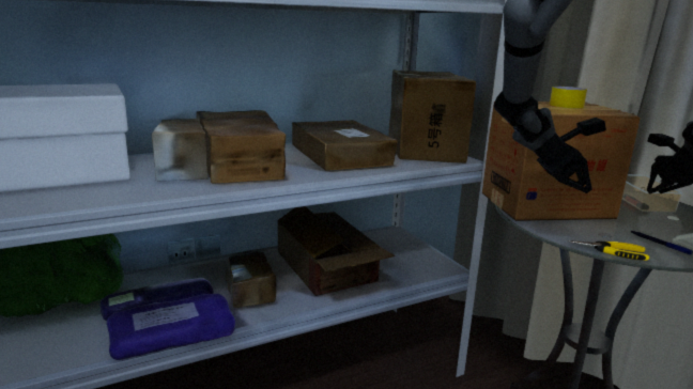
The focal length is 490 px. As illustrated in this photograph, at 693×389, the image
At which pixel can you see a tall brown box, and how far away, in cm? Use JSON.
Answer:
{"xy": [420, 102], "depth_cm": 146.4}

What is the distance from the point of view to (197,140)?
48.29 inches

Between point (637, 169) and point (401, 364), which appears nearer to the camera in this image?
point (637, 169)

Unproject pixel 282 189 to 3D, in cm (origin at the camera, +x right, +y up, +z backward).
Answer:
(-15.9, 1.2, -122.0)

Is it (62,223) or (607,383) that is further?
(607,383)

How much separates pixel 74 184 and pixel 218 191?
1.143ft

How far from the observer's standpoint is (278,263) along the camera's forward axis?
1.67 meters

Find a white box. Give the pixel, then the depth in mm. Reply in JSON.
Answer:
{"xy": [50, 139], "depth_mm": 1127}

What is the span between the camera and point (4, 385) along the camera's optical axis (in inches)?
42.36

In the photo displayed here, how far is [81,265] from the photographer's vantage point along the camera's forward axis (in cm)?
133.7

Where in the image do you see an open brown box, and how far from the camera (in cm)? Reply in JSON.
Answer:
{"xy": [308, 243], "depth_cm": 151.7}

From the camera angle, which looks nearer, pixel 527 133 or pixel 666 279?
pixel 527 133

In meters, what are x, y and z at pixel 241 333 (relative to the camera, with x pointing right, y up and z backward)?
(-0.278, -0.368, -1.292)

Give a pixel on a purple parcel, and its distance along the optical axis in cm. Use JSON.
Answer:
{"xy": [213, 324], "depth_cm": 124.5}

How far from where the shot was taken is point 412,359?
6.059 ft

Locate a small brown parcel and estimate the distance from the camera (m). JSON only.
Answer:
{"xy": [244, 289], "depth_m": 1.384}

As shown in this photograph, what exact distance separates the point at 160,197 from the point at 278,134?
319 millimetres

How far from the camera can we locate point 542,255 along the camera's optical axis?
5.524ft

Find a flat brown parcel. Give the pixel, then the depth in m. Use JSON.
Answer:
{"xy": [352, 135], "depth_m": 1.473}

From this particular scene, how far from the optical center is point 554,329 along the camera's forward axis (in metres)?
1.76

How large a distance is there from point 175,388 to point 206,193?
2.823 feet

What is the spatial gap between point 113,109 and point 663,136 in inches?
53.23

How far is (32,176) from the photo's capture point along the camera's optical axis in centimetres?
113.3
